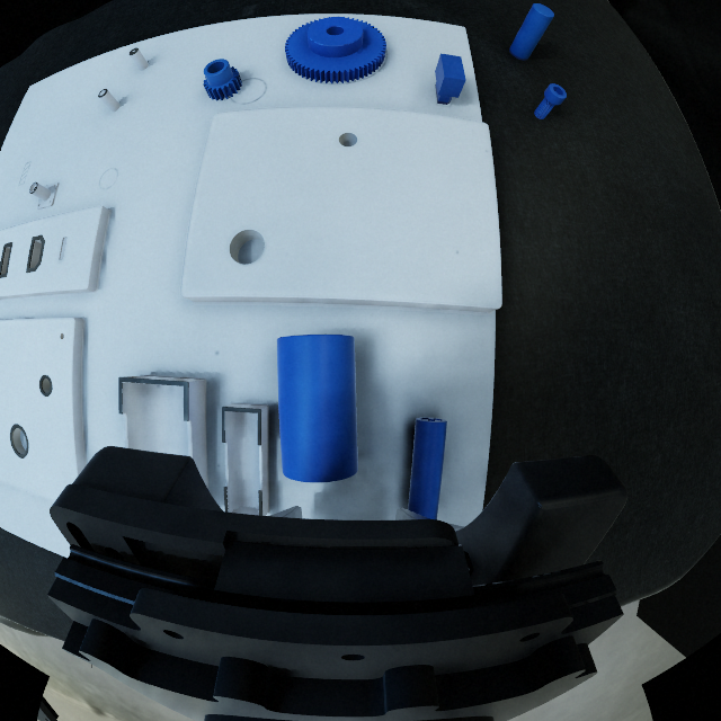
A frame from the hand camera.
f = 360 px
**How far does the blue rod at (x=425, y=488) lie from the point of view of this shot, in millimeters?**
The distance from the camera to the blue rod at (x=425, y=488) is 154 mm.

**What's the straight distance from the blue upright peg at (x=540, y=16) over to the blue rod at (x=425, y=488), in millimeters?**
The Euclidean distance from the blue upright peg at (x=540, y=16) to the blue rod at (x=425, y=488) measures 294 mm.

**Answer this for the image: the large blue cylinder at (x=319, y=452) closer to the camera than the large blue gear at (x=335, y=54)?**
yes

